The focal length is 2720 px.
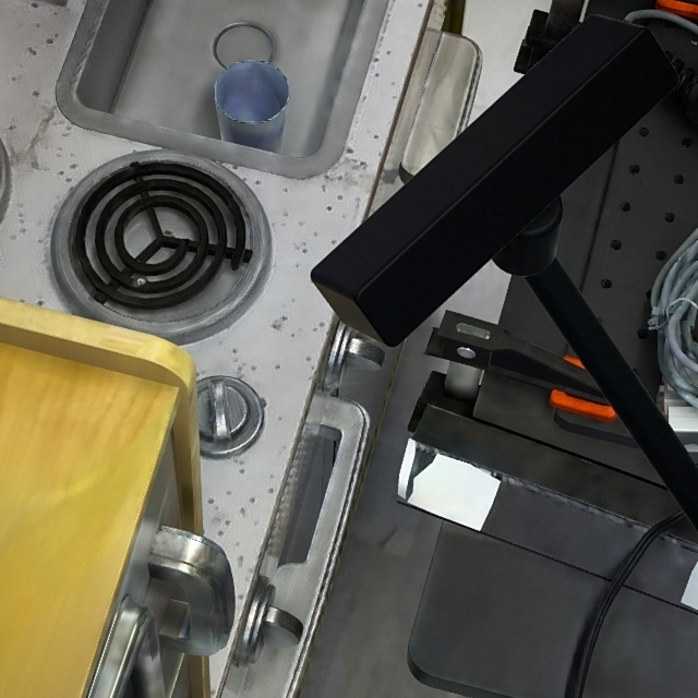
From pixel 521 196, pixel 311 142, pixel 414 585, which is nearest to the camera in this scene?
pixel 521 196

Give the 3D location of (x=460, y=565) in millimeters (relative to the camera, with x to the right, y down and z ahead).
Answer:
(58, 112, 1415)

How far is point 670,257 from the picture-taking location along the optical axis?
58.69 inches

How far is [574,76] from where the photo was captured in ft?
3.46

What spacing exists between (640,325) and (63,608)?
19.10 inches

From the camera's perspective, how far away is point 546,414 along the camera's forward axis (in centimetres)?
145.7

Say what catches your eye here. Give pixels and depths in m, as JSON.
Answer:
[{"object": "stove knob", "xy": [225, 418], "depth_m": 1.591}, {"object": "coiled grey cable", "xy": [675, 283], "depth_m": 1.446}, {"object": "cup", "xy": [242, 108], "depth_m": 1.767}]

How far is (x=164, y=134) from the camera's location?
169.9 centimetres

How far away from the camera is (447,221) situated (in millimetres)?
1033

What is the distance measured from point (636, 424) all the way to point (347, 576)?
106.8cm

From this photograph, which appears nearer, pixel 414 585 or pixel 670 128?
pixel 670 128

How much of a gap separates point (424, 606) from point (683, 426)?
162 millimetres

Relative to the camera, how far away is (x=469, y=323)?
4.698 ft

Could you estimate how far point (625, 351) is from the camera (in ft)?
4.80

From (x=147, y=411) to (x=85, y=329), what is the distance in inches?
1.67

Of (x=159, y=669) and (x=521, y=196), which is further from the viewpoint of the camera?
(x=159, y=669)

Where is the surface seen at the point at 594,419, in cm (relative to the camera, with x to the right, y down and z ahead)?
(13.0, 3.7, 144.4)

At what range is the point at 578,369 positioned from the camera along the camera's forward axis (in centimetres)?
143.3
